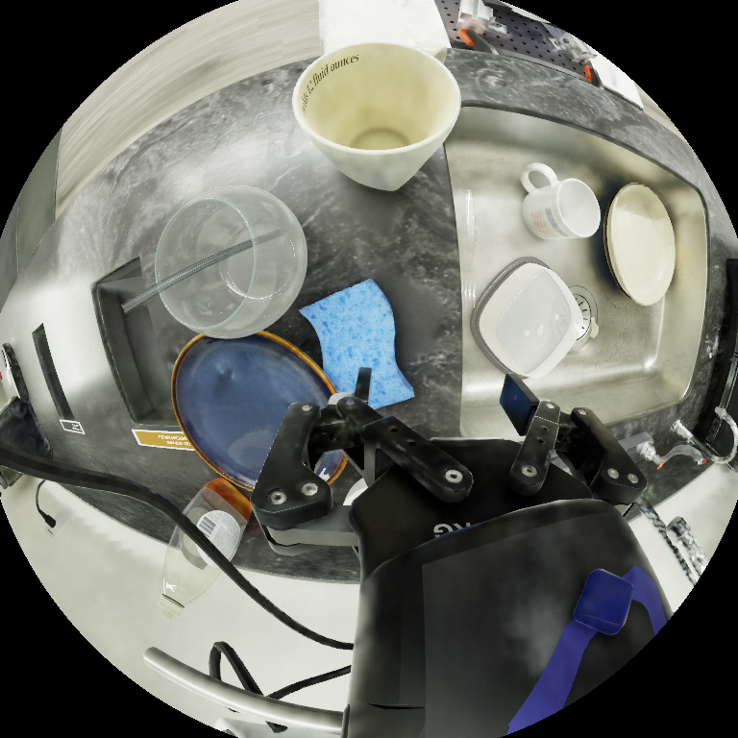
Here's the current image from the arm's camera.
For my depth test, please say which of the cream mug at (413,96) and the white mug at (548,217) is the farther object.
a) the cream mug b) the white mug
b) the white mug
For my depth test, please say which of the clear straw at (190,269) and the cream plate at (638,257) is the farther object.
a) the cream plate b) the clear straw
a) the cream plate
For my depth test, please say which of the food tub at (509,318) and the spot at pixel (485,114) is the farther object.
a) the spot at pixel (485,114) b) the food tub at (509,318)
b) the food tub at (509,318)
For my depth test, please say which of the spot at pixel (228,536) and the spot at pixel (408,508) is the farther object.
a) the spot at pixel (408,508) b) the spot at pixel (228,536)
b) the spot at pixel (228,536)
